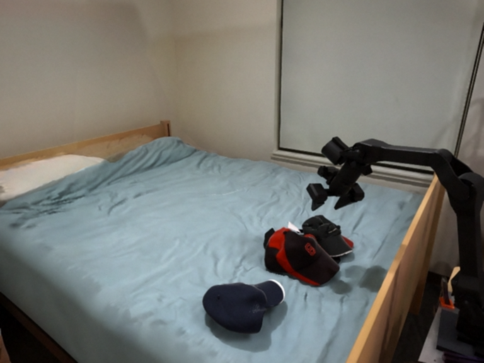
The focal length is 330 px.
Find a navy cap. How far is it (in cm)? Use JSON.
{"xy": [236, 305], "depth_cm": 85.7}
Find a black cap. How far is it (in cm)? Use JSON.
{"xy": [332, 244], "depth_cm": 121.2}
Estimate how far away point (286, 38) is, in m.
2.425
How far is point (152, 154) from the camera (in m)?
2.182
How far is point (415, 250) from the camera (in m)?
1.275
